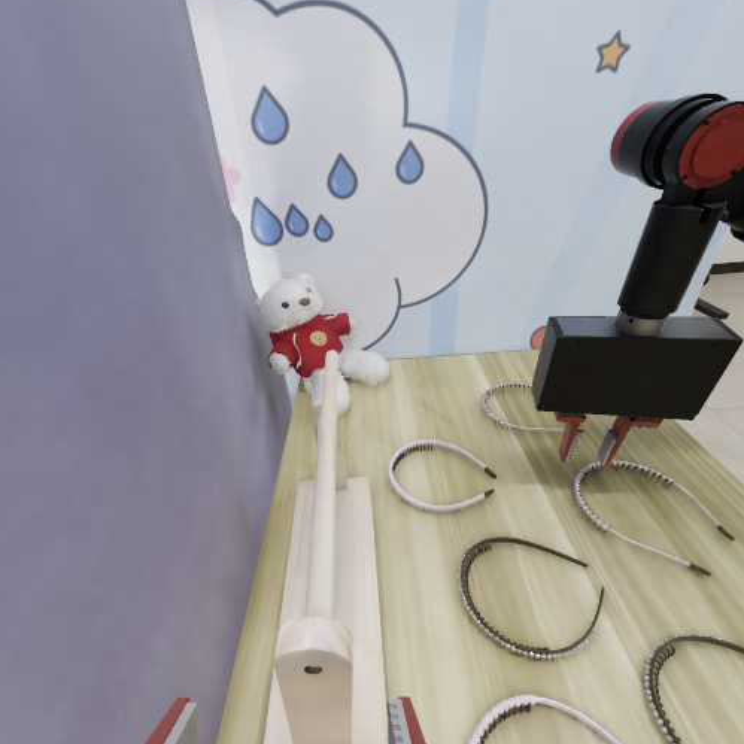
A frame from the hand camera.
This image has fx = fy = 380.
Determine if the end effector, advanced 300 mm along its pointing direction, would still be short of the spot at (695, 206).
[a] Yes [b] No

[b]

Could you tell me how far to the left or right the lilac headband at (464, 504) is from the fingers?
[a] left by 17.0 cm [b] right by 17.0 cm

[b]

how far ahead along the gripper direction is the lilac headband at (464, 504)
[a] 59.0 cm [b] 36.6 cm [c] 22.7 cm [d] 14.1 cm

[b]

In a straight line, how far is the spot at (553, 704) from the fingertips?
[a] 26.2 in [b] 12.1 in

[b]

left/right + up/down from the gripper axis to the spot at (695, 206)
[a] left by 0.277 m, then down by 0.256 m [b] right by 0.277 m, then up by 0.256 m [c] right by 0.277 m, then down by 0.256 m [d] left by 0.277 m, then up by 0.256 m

[b]

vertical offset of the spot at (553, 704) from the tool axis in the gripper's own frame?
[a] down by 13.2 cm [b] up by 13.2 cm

[a]

